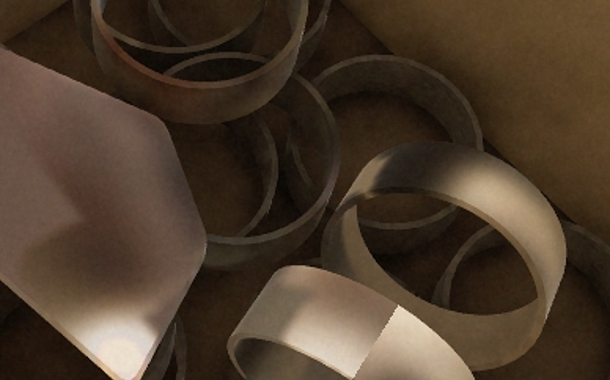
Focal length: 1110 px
How much distance separates the camera from the ring at pixel [474, 168]? A rough figure will do.
~38 centimetres
From the camera's point of view, which is nearer: the point at [566, 187] or the point at [541, 303]?
the point at [541, 303]
which one closer to camera, the point at [466, 182] or the point at [579, 297]?
the point at [466, 182]
At what distance from the camera does the point at [606, 201] appear? A rough figure will do.
~47 centimetres
From the camera's point of view, which is nearer: the point at [503, 206] or the point at [587, 167]?
the point at [503, 206]
Kindly provide the distance between the point at [466, 182] and the point at [541, 303]. A rough figure will do.
~5 centimetres
